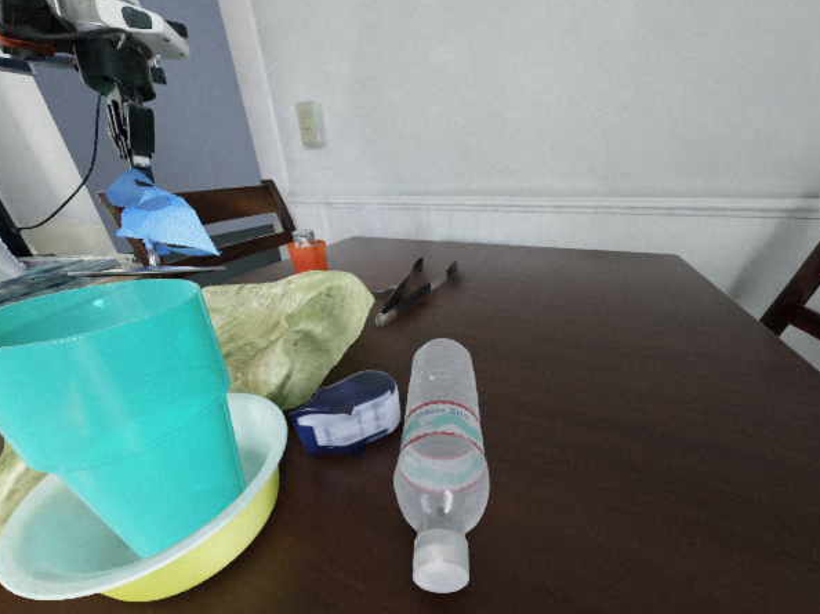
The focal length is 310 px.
Planning a pinch grasp: is the clear plastic bottle at <446, 450> narrower than the 10 cm finger gap? Yes or no?
Yes

What's the range from the camera to the teal cup at <123, 375>? Report lengths in cm. Leave out the unit.
13

What is the true 3D distance from the small blue white pack at <334, 421> to the teal cup at <123, 375>? Report lengths in cm. Leave out the unit.
14

